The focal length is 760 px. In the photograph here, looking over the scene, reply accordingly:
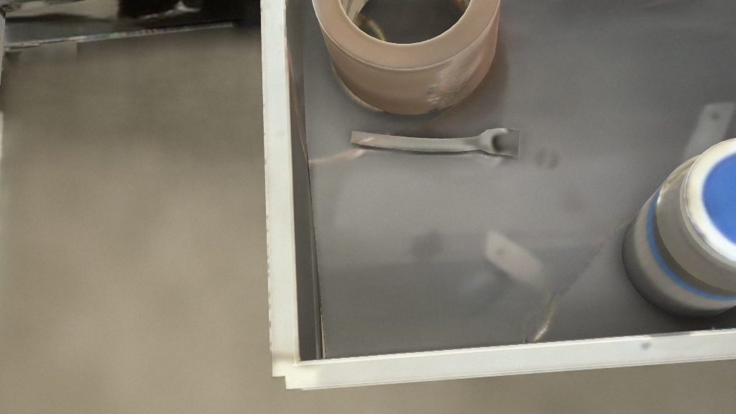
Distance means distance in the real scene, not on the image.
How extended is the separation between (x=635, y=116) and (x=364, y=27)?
0.197 meters

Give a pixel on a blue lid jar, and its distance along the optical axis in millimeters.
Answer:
(650, 259), 442 millimeters

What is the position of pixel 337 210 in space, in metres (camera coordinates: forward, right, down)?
(0.516, -0.021, 0.002)

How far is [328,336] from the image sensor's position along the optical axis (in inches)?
19.49

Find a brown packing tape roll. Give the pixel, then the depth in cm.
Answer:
(432, 83), 47.0 cm

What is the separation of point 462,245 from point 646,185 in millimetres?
127

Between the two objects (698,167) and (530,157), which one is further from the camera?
(530,157)

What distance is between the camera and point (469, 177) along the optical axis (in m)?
0.513

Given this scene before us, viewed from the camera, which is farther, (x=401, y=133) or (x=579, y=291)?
(x=401, y=133)

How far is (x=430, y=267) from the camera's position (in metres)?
0.500

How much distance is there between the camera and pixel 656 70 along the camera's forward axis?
20.45 inches

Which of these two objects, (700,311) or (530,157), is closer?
(700,311)

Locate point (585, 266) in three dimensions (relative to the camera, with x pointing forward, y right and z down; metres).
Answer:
(0.491, 0.140, 0.038)

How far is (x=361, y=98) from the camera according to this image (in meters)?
0.515

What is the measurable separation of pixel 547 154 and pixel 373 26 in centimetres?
15.4

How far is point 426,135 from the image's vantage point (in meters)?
0.523

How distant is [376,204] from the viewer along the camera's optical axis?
0.514 meters

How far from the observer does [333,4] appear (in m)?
0.464

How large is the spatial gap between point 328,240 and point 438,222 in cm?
7.5
